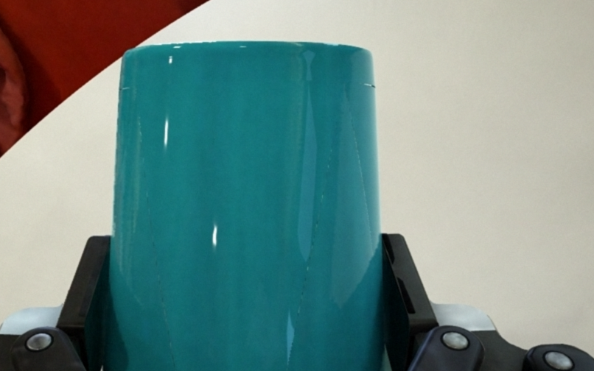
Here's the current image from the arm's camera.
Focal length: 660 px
Q: Farther one, point (488, 357) or point (568, 173)?
A: Point (568, 173)
Q: Kindly provide the distance between point (433, 167) and point (545, 84). Report lengths in mm.
A: Roughly 83mm
Q: Camera distance of point (433, 167) (mm)?
A: Roughly 392mm
Q: Point (568, 173) and point (488, 357): distance (mm)?
A: Roughly 239mm
Q: Estimate the real-world distance between point (393, 99) and point (47, 287). Report lengths in mm.
A: Roughly 280mm
